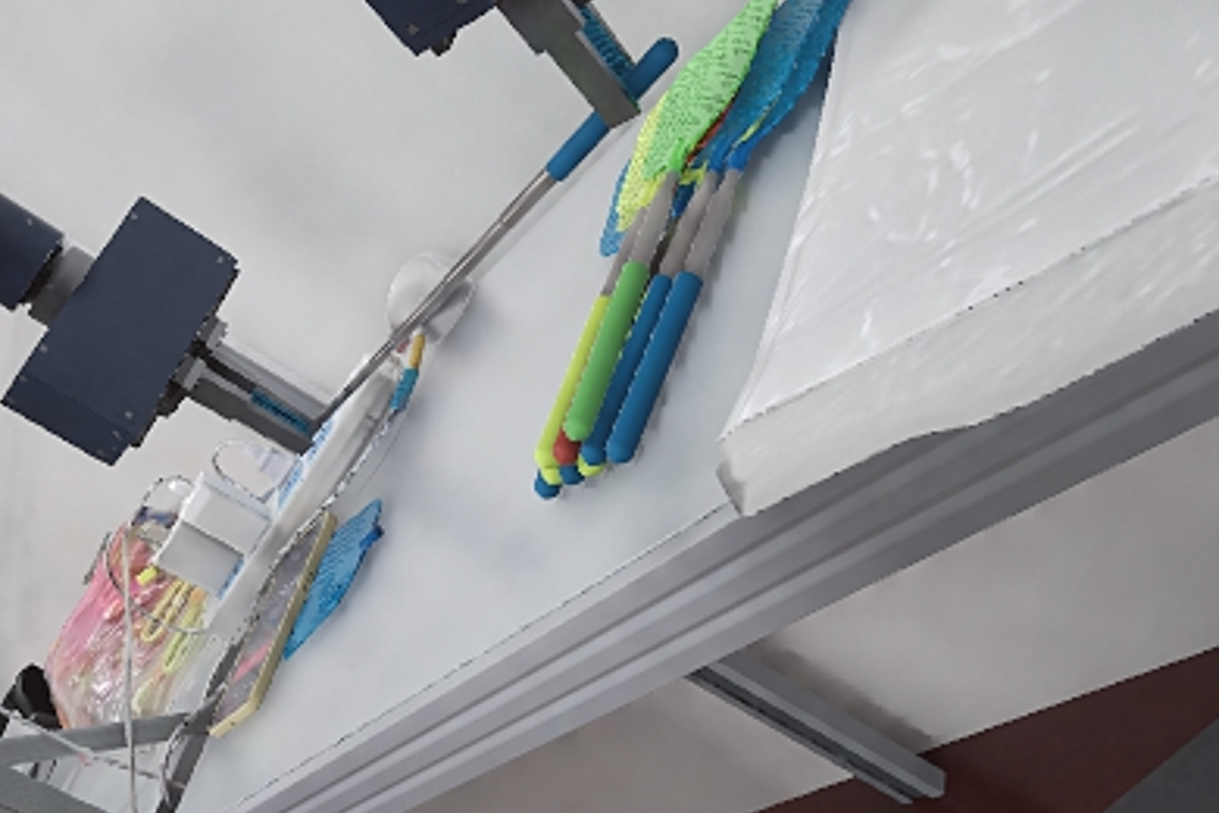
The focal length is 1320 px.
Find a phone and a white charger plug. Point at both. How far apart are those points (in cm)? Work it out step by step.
Phone: at (267, 626), depth ≈ 91.5 cm
White charger plug: at (207, 511), depth ≈ 97.8 cm
Gap in the image plane ≈ 9.5 cm
Depth gap = 97.8 − 91.5 = 6.3 cm
Total distance = √(gap in the image plane² + depth gap²) = √(9.5² + 6.3²) = 11.4 cm
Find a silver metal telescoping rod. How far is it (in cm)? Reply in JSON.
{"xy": [511, 220], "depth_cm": 67.7}
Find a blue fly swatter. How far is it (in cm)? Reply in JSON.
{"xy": [798, 17], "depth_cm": 61.7}
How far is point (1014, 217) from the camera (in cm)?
38.0
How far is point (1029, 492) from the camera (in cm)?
39.9
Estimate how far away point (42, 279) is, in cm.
78.0
